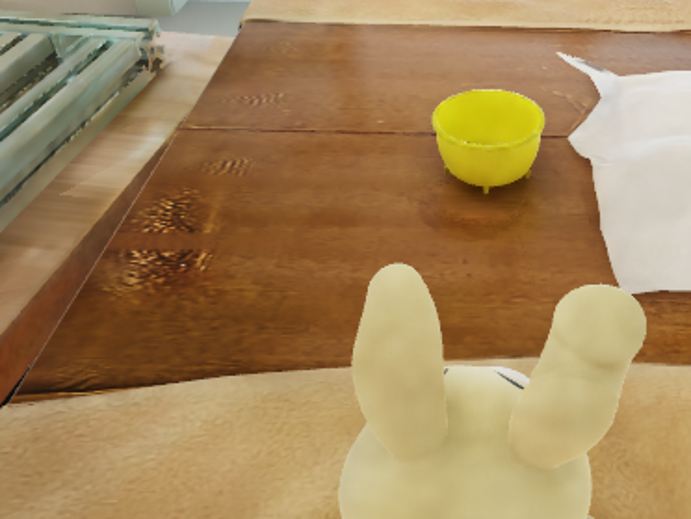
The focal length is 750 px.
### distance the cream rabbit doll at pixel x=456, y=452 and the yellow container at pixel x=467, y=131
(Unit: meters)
About 0.285 meters

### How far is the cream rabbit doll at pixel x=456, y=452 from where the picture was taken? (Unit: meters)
About 0.168 meters

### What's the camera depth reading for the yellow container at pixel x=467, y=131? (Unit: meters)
About 0.424 meters

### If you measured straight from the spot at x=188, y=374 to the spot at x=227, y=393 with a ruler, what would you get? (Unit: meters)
About 0.026 meters

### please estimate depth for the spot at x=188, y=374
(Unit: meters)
About 0.331 meters

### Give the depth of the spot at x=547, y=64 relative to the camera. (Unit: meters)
About 0.499 meters

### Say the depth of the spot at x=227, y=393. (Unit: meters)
About 0.314 meters

